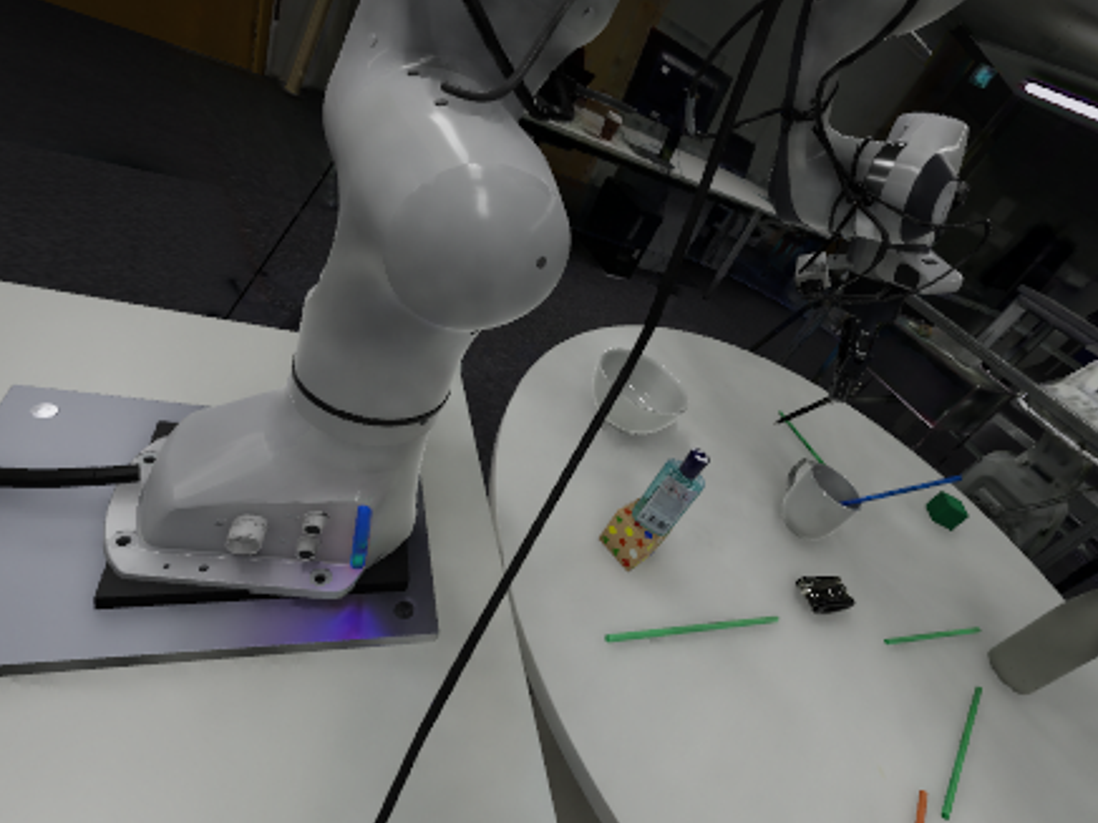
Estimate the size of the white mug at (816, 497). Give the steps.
Actual span ≈ 12.2 cm
Endpoints: (788, 527), (840, 474)
Span in pixels = sqrt((840 - 788)^2 + (527 - 474)^2) = 74 px
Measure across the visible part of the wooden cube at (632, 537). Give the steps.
Actual span ≈ 6.1 cm
Endpoints: (614, 513), (647, 556)
Span in pixels = sqrt((647 - 614)^2 + (556 - 513)^2) = 54 px
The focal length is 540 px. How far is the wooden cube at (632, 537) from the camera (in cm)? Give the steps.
Depth = focal length * actual span / span in pixels = 540 * 6.1 / 54 = 61.0 cm
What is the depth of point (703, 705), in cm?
54.2
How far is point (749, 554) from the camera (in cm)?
75.5
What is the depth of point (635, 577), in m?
0.628
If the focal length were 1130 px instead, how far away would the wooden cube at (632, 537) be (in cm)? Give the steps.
Depth = focal length * actual span / span in pixels = 1130 * 6.1 / 54 = 127.6 cm
